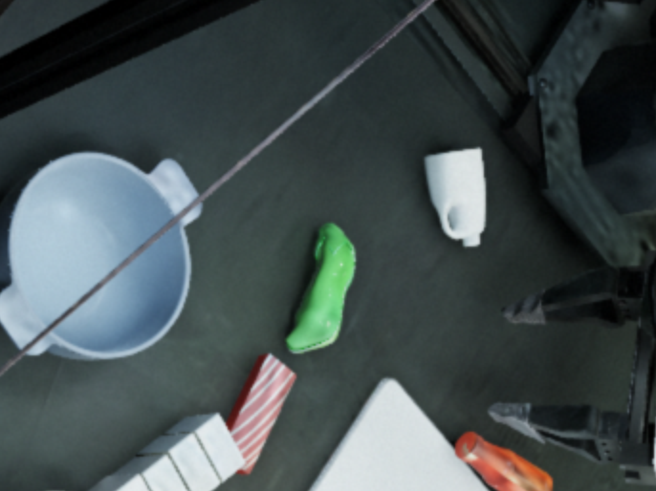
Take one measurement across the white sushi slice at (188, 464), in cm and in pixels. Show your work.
True size ≈ 4.7 cm
Edges: (157, 439), (216, 487)
Size in pixels = sqrt((216 - 157)^2 + (487 - 439)^2) = 76 px
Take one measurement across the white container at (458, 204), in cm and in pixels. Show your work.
True size ≈ 7.0 cm
Edges: (451, 150), (465, 246)
Size in pixels = sqrt((465 - 451)^2 + (246 - 150)^2) = 97 px
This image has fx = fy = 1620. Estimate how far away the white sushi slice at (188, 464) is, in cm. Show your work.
Distance = focal length * true size / size in pixels = 1620 * 4.7 / 76 = 100.2 cm
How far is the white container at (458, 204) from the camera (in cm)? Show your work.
Distance = focal length * true size / size in pixels = 1620 * 7.0 / 97 = 116.9 cm
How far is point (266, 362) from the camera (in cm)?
103.6
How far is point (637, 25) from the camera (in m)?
1.258
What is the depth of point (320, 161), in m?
1.094
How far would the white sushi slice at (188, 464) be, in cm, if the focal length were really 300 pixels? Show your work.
Distance = focal length * true size / size in pixels = 300 * 4.7 / 76 = 18.6 cm
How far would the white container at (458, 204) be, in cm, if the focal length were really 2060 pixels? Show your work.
Distance = focal length * true size / size in pixels = 2060 * 7.0 / 97 = 148.7 cm
